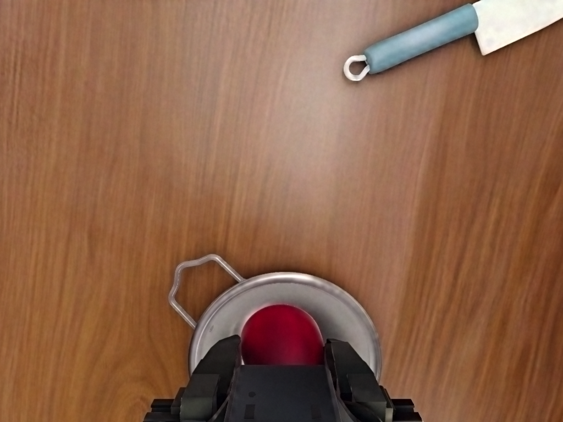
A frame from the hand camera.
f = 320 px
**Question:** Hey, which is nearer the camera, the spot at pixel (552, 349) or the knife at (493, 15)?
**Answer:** Looks like the knife at (493, 15).

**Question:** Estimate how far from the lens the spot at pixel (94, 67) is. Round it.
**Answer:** 17 centimetres or so.

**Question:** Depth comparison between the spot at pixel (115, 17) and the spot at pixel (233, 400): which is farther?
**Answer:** The spot at pixel (115, 17) sits farther back.

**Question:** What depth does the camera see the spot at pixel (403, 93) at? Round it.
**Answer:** Its depth is about 18 centimetres.

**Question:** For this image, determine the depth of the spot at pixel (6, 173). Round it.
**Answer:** It's 18 centimetres away.

